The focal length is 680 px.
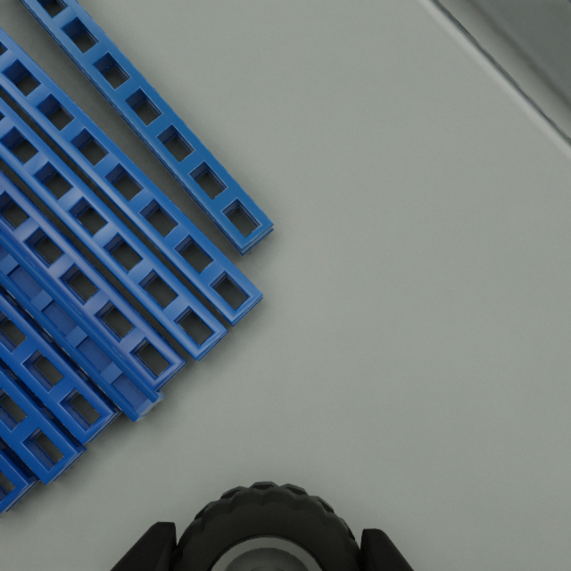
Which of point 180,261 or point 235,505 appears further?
point 180,261

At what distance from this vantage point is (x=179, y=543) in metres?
0.099

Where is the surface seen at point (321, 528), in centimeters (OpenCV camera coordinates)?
(0.5, 3.5, 9.8)

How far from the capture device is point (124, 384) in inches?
5.91

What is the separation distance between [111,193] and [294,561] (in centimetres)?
9.2

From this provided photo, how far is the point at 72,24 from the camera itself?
162 mm

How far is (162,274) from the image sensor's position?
0.504ft

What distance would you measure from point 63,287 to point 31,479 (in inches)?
1.68

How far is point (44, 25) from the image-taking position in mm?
161

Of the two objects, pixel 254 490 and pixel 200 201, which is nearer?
pixel 254 490

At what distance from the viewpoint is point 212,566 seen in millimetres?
98

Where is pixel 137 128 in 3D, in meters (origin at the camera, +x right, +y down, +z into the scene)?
(-0.034, -0.036, 0.158)

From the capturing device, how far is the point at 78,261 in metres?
0.154

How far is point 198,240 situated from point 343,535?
0.078 meters

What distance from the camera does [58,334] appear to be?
0.490 ft

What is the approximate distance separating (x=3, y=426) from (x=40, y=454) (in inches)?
0.41
